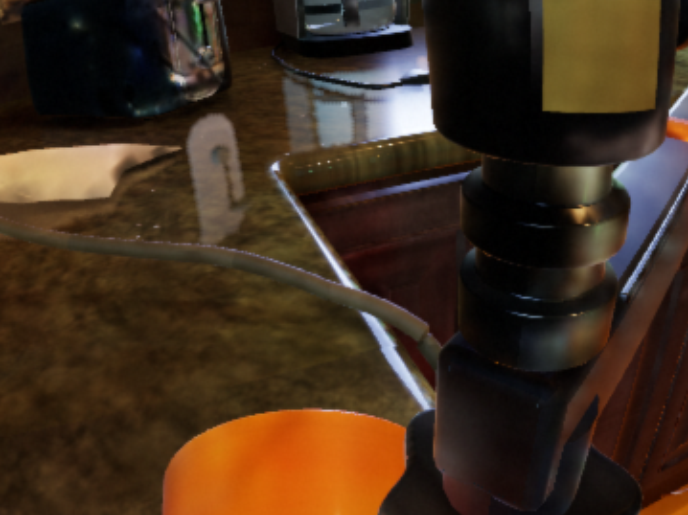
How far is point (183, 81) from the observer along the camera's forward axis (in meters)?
0.657

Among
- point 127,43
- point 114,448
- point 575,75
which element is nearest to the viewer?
point 575,75

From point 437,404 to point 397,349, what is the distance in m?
0.201

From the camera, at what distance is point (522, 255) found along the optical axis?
0.062m

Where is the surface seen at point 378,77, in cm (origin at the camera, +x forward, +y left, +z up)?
(76.4, -4.6, 23.0)

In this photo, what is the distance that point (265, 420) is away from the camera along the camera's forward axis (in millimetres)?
134

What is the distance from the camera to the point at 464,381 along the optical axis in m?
0.074

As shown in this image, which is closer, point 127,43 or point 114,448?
point 114,448

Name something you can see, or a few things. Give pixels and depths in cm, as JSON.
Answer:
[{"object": "toaster", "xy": [173, 8], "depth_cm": 62.0}, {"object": "beige sheet", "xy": [2, 175], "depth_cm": 50.6}, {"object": "power cord", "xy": [345, 297], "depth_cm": 28.7}]

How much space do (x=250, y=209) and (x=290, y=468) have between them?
1.036ft

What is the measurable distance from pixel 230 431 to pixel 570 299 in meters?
0.092

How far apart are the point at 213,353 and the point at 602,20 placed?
0.259 meters

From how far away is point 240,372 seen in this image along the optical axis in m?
0.268

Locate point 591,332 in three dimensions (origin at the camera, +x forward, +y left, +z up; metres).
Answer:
(0.066, -0.028, -0.008)

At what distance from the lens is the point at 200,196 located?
17.93 inches

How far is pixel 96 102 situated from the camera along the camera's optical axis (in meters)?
0.676

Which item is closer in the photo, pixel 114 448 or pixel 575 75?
pixel 575 75

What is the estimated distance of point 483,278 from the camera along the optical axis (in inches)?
2.77
